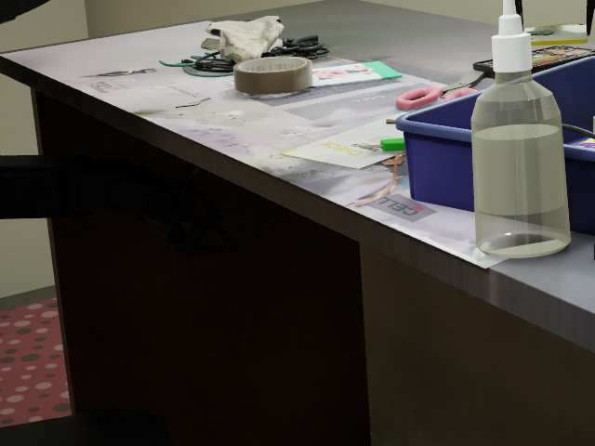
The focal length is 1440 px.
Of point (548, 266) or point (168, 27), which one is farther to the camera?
point (168, 27)

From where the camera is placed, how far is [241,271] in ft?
7.698

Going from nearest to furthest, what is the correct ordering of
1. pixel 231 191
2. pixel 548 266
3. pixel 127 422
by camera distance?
pixel 548 266 → pixel 127 422 → pixel 231 191

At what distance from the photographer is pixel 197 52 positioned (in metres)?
1.975

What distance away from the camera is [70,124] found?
2135 millimetres

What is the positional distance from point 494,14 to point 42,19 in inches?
61.90

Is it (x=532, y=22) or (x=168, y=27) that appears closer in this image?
(x=532, y=22)

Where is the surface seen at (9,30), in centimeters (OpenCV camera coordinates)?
(-66.3, -44.4, 331.1)

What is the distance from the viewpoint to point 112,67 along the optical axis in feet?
6.280

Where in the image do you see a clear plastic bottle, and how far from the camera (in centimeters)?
(528, 224), 106.5 centimeters

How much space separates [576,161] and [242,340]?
132.3 cm

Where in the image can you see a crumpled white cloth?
(248, 38)

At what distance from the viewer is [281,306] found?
2402 millimetres

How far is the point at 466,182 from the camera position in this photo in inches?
47.15

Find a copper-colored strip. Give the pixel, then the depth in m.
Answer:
(388,163), 1.353 m

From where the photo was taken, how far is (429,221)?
1.184m

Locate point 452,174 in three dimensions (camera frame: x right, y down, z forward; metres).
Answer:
(0.130, -0.041, 1.206)

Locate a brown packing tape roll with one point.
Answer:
(249,82)

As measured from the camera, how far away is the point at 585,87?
1.408m

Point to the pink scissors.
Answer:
(462, 87)

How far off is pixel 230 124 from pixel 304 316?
0.914 meters

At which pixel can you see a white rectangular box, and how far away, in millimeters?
(553, 38), 1570 millimeters

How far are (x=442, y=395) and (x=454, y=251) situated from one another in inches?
51.53
